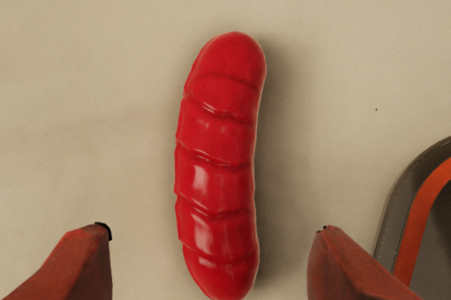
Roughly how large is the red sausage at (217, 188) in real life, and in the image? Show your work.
True span ≈ 9.1 cm
Opposite edges: (213, 299), (223, 33)
Apparent span = √((223 − 213)² + (299 − 33)²) = 266 px
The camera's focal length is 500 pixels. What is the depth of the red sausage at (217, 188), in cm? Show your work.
Distance = focal length × true span / apparent span = 500 × 9.1 / 266 = 17.1 cm
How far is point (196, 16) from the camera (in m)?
0.200
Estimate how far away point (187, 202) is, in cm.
16.7
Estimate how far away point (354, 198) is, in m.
0.190
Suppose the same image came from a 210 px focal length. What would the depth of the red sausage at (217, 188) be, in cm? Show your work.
Distance = focal length × true span / apparent span = 210 × 9.1 / 266 = 7.2 cm
